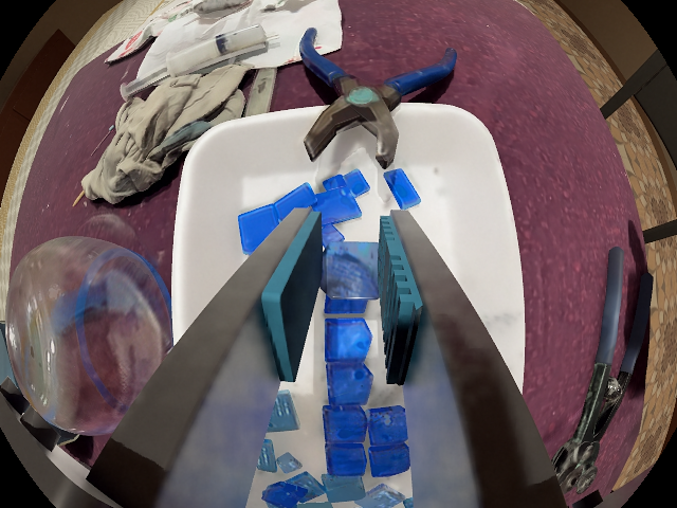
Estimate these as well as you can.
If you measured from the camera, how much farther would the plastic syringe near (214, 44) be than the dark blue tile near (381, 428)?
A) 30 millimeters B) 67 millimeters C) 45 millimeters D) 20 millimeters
A

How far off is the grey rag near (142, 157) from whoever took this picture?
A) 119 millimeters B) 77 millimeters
A

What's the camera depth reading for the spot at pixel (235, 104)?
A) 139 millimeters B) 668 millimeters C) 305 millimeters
A

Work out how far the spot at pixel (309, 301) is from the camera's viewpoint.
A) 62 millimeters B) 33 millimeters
A

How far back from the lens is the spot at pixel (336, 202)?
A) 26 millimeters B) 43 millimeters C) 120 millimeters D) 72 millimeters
C

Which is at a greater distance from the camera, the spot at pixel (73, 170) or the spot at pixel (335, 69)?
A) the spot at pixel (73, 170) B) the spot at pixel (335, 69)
A

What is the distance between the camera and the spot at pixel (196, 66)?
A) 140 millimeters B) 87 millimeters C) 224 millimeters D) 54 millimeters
A

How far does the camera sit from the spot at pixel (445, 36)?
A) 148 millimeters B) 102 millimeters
A

